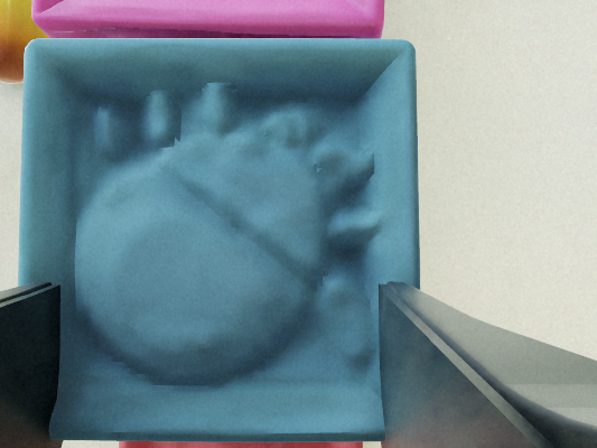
Operator: Is the surface at (78, 380) nearer the camera than the surface at (425, 87), or is it the reverse?
Robot: The surface at (78, 380).
Operator: Guess how far the dark teal block at pixel (175, 166) is from the lens.
Robot: 100 millimeters.
Operator: Need depth of the surface at (438, 244) from the camera.
Robot: 215 millimeters.
Operator: From where this photo was taken, how far away is the surface at (449, 92)?
Robot: 219 millimeters.
